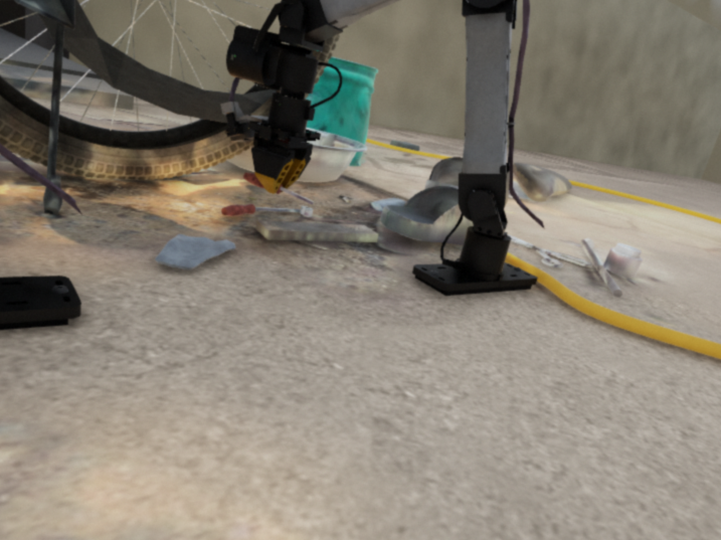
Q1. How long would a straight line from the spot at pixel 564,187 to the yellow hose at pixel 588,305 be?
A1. about 137.1 cm

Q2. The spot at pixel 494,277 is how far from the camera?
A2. about 76.9 cm

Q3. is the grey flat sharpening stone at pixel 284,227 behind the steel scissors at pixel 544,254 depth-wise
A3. no

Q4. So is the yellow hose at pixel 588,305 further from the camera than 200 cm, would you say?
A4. no

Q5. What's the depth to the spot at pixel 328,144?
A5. about 144.9 cm

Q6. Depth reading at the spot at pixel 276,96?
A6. about 80.4 cm

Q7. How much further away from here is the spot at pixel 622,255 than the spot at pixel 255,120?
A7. about 20.2 cm

